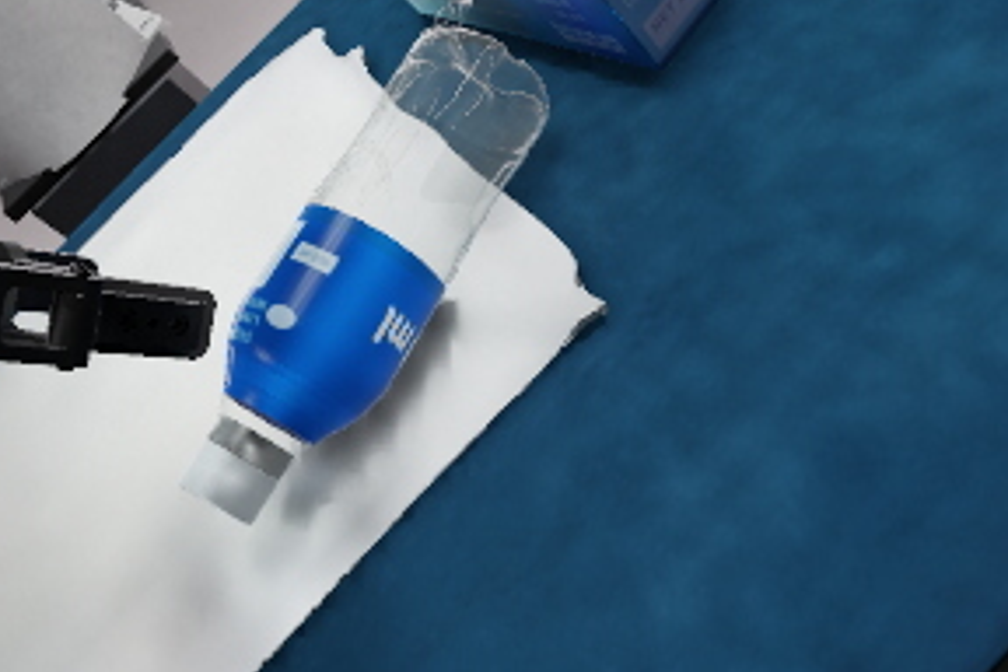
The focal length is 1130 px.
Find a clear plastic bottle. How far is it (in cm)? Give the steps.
Pixel: (379, 222)
Edges: (242, 458), (503, 48)
Span in the image = √((503 - 242)² + (458 - 48)²) = 486 px
Real span ≈ 18.0 cm
Distance = focal length × real span / span in the image = 1130 × 18.0 / 486 = 41.9 cm
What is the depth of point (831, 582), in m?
0.283
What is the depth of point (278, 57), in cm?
70.2
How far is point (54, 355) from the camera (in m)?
0.294
